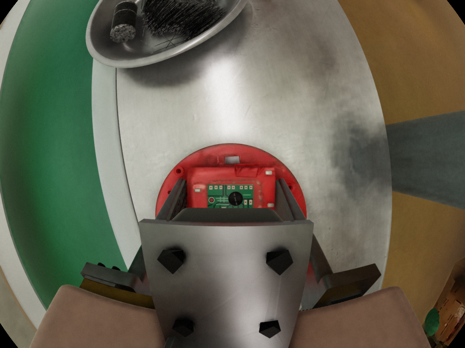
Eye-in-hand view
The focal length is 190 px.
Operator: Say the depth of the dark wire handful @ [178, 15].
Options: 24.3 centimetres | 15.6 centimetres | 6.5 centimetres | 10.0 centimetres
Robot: 15.6 centimetres
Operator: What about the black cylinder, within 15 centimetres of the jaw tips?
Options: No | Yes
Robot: No
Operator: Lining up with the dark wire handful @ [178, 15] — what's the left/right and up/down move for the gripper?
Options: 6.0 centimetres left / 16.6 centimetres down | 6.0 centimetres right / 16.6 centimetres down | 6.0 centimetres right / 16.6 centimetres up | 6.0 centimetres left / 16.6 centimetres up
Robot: 6.0 centimetres left / 16.6 centimetres up
